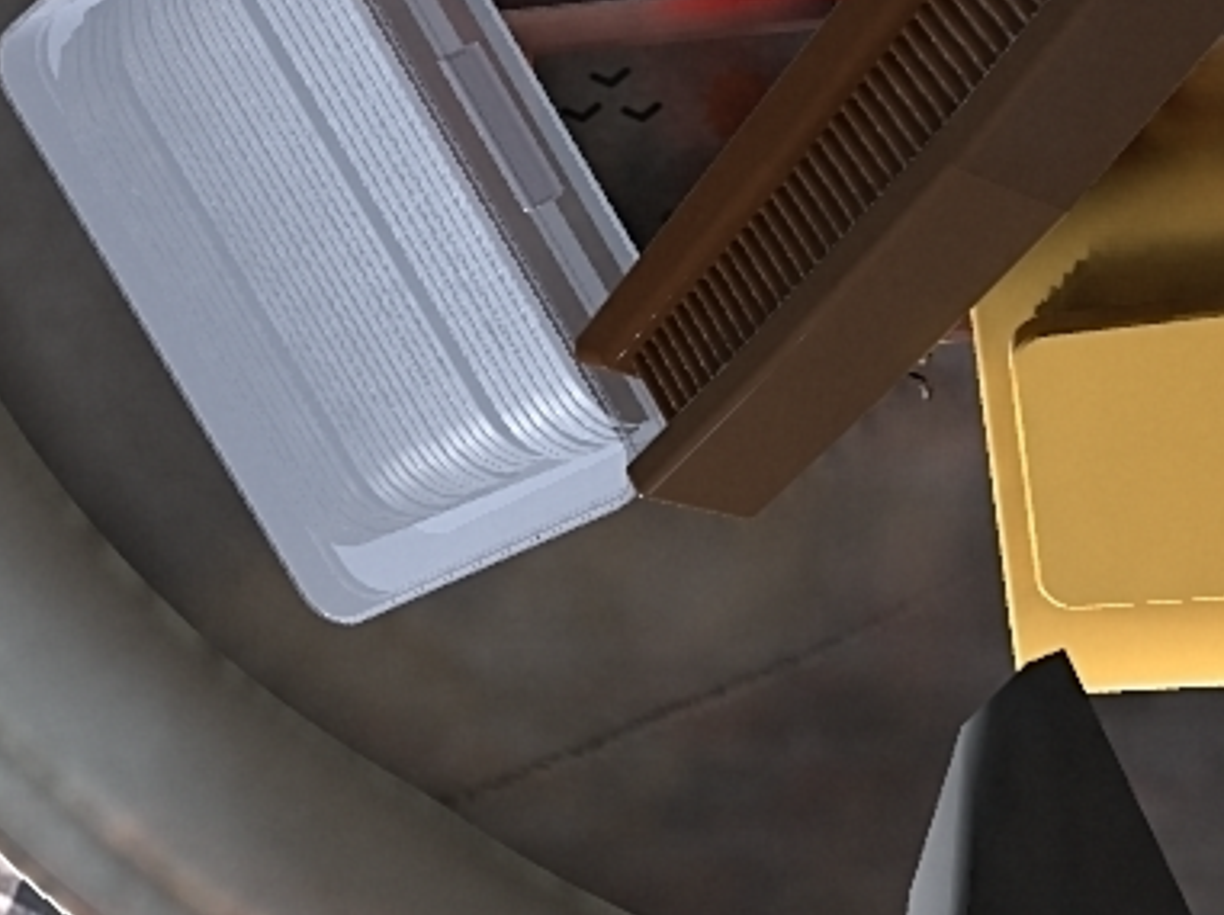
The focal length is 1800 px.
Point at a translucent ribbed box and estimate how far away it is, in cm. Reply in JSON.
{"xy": [409, 361], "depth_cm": 18.9}
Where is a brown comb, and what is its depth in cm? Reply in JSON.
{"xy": [975, 146], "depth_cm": 13.7}
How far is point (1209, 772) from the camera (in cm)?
21.3
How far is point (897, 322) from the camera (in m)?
0.150
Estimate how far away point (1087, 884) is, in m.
0.093
